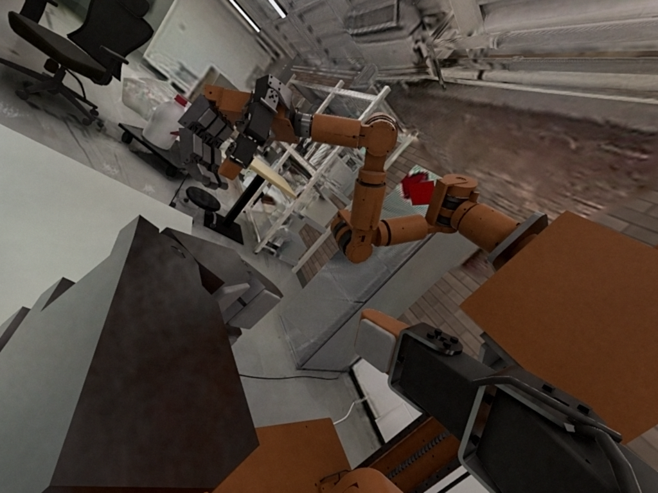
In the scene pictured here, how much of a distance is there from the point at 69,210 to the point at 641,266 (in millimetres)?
982

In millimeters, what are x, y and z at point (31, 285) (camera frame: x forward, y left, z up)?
(310, 365, -48)

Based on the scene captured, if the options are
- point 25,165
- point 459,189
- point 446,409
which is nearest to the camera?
point 446,409

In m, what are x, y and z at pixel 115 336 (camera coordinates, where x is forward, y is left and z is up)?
(0.032, 0.027, -0.011)

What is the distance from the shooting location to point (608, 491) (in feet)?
0.213

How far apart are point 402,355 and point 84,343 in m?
0.138

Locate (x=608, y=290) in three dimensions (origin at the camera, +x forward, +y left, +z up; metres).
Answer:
(0.439, -0.488, -0.077)

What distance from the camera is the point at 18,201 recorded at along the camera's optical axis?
1.255ft

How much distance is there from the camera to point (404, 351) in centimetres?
14.0

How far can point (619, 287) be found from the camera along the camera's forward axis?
0.432m

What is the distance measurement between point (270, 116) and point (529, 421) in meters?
0.445

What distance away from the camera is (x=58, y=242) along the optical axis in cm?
37.7

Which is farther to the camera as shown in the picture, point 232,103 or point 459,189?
point 459,189

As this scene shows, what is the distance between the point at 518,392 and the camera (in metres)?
0.091

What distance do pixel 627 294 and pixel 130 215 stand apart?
0.941 metres

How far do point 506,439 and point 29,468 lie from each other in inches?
5.02

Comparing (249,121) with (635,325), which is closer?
(249,121)

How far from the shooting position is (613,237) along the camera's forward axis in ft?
1.509

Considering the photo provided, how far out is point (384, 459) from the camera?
2.646 ft

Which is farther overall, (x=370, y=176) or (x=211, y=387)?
(x=370, y=176)

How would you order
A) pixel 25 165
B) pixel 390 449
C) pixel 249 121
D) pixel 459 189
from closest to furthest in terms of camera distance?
pixel 249 121 → pixel 25 165 → pixel 459 189 → pixel 390 449

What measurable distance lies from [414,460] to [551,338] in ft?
1.802

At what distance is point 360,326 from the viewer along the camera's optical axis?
5.92 inches
